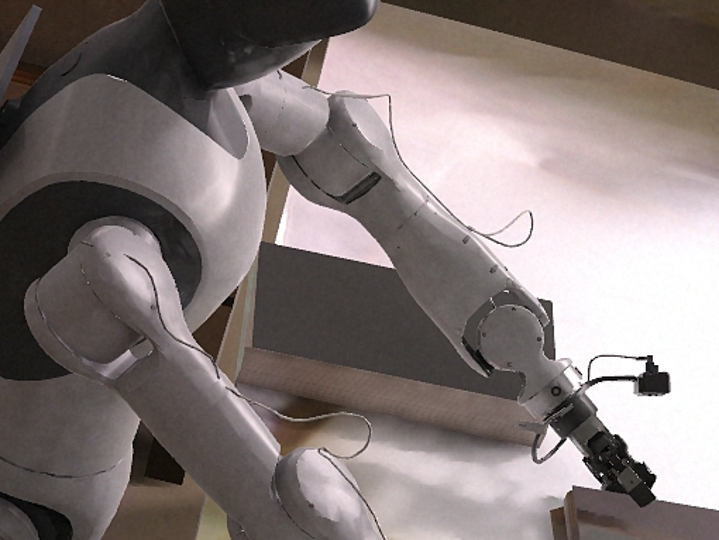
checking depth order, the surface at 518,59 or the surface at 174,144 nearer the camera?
the surface at 174,144

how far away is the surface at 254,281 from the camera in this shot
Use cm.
~450 centimetres

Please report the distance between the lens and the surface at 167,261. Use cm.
~368 centimetres

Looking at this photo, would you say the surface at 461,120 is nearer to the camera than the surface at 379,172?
no

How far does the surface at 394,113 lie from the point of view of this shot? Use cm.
~508 centimetres

